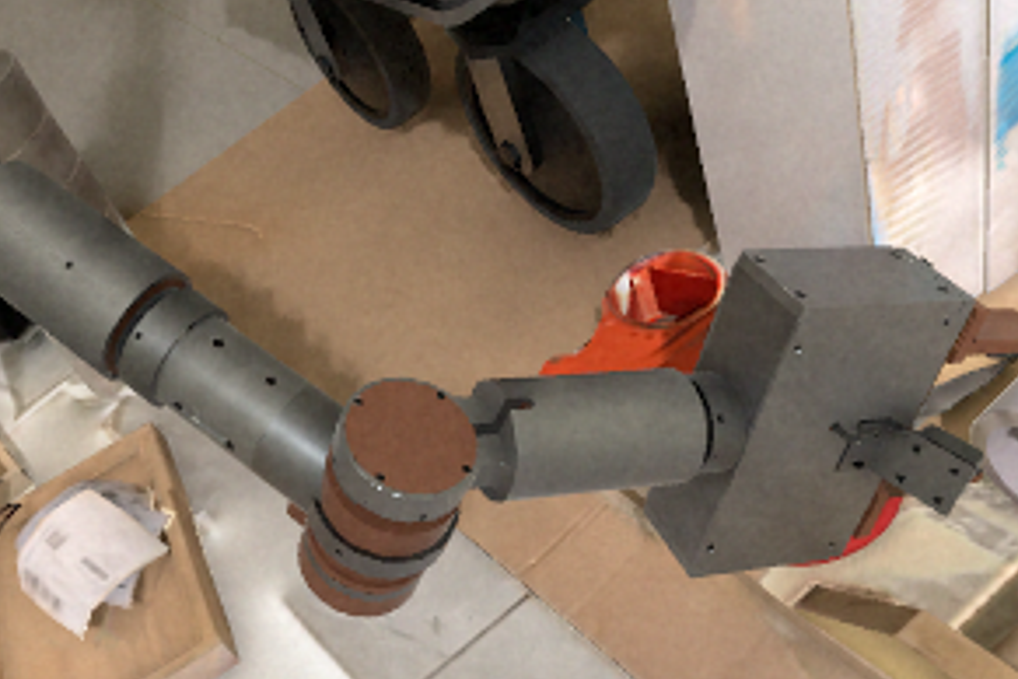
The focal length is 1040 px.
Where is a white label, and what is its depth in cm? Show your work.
Position in the image: (68, 575)
Opposite edges: (36, 604), (125, 512)
Apparent size = √((125 − 36)² + (604 − 512)²) = 128 px
True size ≈ 8.9 cm
Depth = focal length × true size / apparent size = 1040 × 8.9 / 128 = 72.3 cm
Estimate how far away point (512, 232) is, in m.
0.91
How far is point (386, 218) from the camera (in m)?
1.00
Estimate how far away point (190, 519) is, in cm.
79.7
